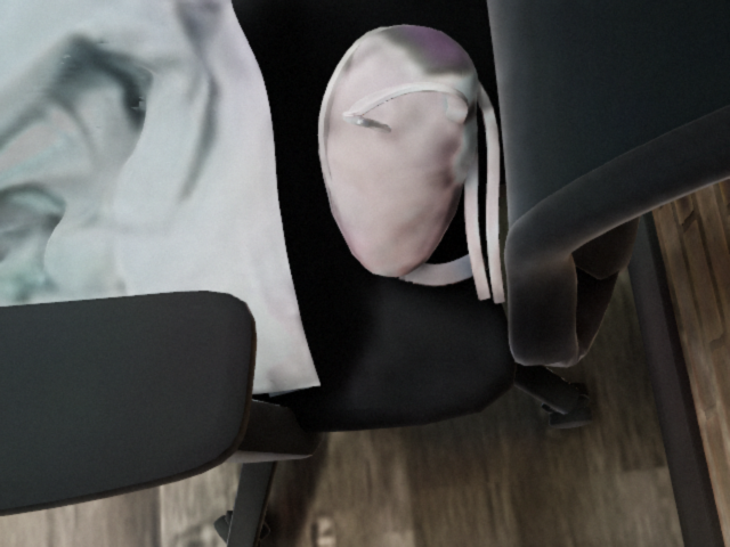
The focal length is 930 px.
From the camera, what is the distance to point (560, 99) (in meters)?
0.454

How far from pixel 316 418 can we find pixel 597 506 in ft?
1.746

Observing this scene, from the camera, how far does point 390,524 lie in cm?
107.7

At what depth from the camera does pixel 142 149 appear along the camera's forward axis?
0.591 meters

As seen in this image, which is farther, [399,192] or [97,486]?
[399,192]

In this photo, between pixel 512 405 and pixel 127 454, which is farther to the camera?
pixel 512 405

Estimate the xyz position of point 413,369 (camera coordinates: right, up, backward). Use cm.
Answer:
(3.5, -7.0, -67.4)

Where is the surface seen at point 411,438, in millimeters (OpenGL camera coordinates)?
(55, -197, -1109)

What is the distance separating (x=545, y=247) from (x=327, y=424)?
0.893ft

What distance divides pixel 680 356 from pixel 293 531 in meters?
0.482

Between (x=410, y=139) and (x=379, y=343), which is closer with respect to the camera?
(x=410, y=139)

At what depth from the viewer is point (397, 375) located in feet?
2.209

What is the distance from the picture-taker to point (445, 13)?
77.4cm

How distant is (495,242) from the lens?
0.637 metres

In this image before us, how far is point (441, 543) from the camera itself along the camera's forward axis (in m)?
1.068

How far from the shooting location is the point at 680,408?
40.38 inches

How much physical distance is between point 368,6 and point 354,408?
0.339m

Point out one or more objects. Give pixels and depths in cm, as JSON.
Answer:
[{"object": "small pink rucksack", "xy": [386, 82], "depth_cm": 57.8}]
